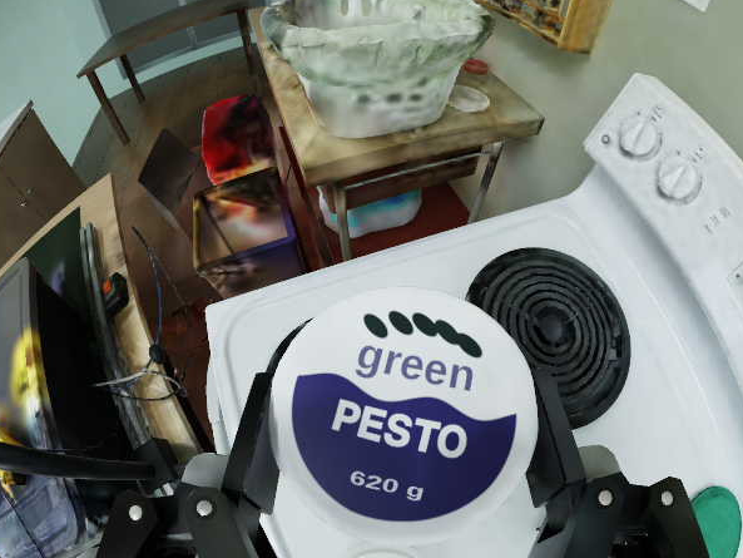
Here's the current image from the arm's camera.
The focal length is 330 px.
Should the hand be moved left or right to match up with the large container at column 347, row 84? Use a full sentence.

Horizontally, the large container at column 347, row 84 is offset from the gripper to the left.

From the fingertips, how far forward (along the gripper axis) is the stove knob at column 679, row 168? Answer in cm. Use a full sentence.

Measured along the approach axis, the fingertips are short of the stove knob at column 679, row 168 by 20.8 centimeters.

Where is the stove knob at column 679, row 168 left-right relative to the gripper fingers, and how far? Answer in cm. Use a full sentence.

In the left-right direction, the stove knob at column 679, row 168 is displaced from the claw by 31.8 centimeters to the right.

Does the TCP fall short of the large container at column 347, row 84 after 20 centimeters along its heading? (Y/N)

Y

